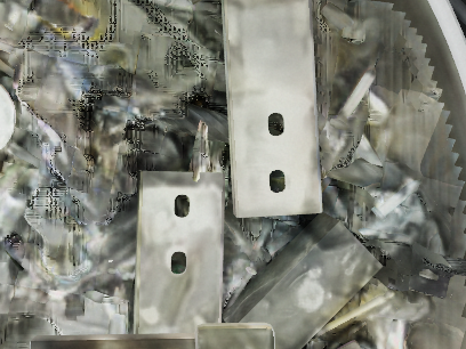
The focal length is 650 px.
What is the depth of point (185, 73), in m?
0.15
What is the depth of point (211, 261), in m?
0.15
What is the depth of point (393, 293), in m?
0.15
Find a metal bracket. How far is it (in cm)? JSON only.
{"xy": [181, 305], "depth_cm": 15.3}
